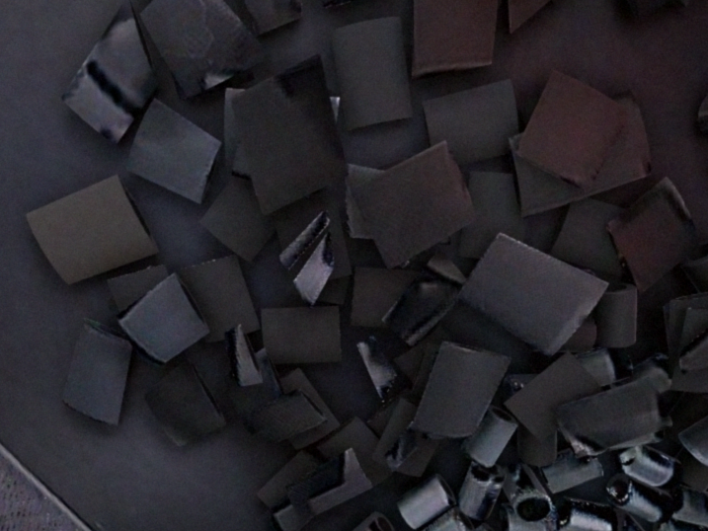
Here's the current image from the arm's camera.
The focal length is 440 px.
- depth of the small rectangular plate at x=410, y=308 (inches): 5.5
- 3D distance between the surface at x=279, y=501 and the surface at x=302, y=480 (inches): 0.6
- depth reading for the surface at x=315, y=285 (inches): 5.3
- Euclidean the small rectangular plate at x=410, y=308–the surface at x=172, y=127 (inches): 3.5
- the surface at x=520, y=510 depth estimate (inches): 5.5
